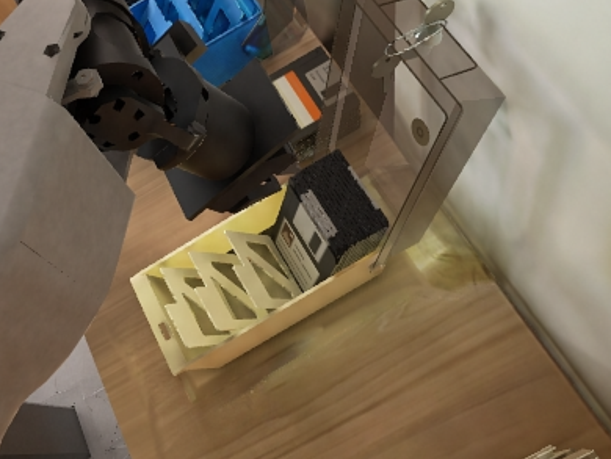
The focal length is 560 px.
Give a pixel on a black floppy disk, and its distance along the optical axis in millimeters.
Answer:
[298,254], 577 millimeters

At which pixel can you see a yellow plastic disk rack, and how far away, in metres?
(218,303), 0.538 metres

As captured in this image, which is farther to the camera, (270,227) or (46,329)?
(270,227)

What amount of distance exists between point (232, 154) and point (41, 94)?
0.152m

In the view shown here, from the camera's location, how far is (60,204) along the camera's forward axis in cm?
22.8

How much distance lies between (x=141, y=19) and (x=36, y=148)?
541 mm

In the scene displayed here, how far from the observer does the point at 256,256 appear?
573 mm

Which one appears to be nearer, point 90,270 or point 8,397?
point 8,397

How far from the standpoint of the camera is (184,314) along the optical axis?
53.5cm

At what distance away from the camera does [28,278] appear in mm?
217

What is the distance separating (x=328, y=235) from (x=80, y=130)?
1.017 ft

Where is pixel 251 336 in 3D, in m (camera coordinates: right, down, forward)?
(-0.054, 0.105, 0.546)

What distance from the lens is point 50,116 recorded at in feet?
0.731

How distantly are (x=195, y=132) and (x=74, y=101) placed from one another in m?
0.074

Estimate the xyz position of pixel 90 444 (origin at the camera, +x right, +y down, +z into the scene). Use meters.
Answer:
(-0.468, 0.466, 1.155)

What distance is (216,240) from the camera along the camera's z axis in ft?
1.933

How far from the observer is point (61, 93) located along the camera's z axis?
236 mm

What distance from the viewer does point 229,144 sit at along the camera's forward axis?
35.7 centimetres

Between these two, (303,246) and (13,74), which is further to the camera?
(303,246)
